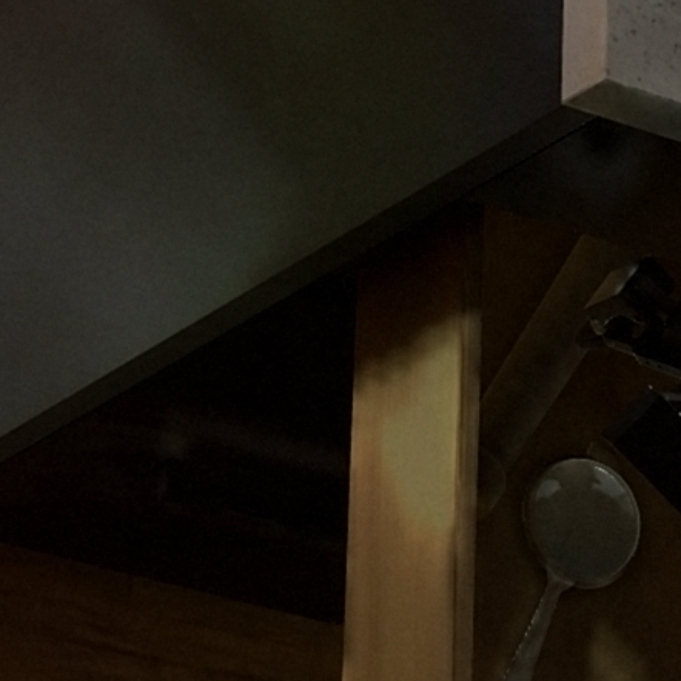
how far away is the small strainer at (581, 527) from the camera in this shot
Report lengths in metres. 2.68 m
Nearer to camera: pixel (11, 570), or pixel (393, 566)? pixel (393, 566)
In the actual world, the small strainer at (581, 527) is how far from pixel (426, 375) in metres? 0.13 m
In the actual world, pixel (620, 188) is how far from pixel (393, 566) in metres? 0.23 m
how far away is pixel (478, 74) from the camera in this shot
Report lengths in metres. 2.56 m
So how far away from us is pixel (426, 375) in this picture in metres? 2.62 m
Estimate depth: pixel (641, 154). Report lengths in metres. 2.53 m
